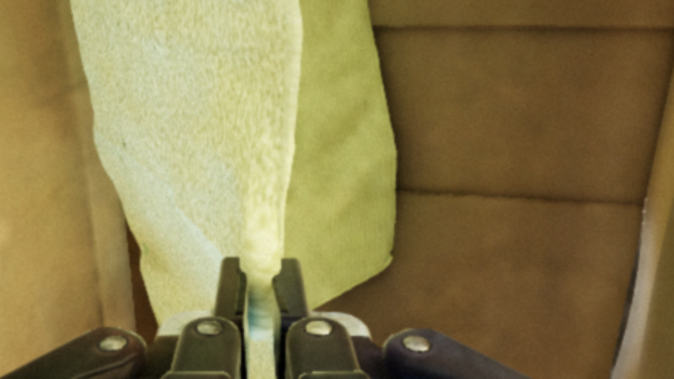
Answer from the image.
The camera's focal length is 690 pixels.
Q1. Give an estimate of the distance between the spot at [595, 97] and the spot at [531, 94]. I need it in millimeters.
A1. The distance is about 35 mm.

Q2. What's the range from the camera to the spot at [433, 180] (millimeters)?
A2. Its depth is about 458 mm.

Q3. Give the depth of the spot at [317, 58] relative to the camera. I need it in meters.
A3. Around 0.41 m.

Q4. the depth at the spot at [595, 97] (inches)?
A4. Its depth is about 17 in.

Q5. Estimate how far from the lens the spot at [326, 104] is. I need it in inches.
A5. It's roughly 16 in from the lens.

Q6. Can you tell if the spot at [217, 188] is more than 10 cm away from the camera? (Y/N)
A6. Y

